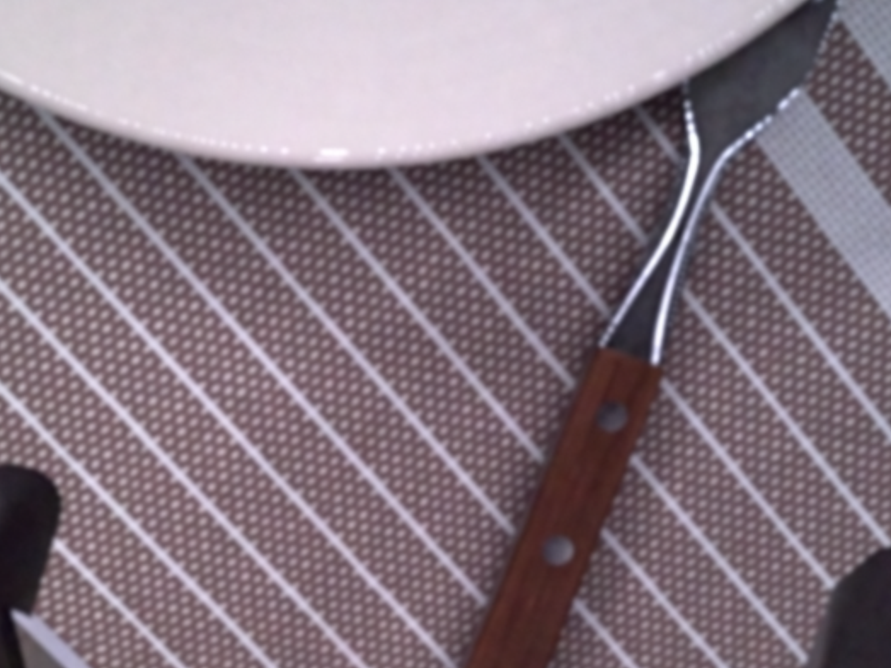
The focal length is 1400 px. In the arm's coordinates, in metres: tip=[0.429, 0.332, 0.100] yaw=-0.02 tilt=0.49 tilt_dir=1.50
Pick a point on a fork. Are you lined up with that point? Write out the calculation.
Fork: pixel (580, 484)
Spot straight below the gripper: (383, 359)
Offset right in the picture ≈ 0.034 m
Offset up in the picture ≈ -0.021 m
Picture right, in the arm's axes = (cos(yaw), sin(yaw)) = (cos(-0.02), sin(-0.02)) = (1.000, -0.020)
Picture up, in the arm's axes = (-sin(yaw), cos(yaw)) = (0.020, 1.000)
Move = offset right × picture right + offset up × picture up = 0.034 × (1.000, -0.020) + (-0.021) × (0.020, 1.000) = (0.034, -0.022) m
Target = tip + move = (0.429, 0.332) + (0.034, -0.022) = (0.463, 0.310) m
Distance to move = √(0.034² + (-0.022)²) = 0.040 m
Lined up (within 0.02 m)? 0.040 ≥ 0.02, so no
